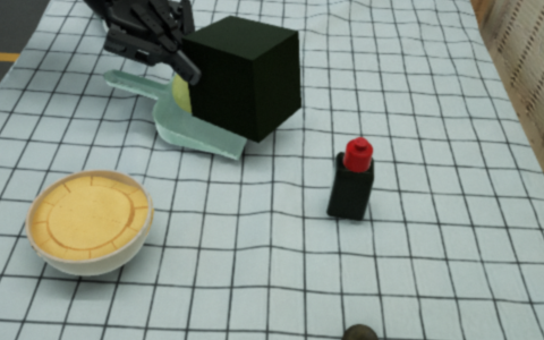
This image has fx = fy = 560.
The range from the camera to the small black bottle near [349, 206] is 23.8 in.
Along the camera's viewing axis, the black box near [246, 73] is 23.2 in out.
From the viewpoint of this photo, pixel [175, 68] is 25.0 in away.
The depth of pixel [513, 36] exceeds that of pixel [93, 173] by 17.4 in.
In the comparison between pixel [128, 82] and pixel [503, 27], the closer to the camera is pixel [128, 82].
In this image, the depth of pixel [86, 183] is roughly 22.9 in.
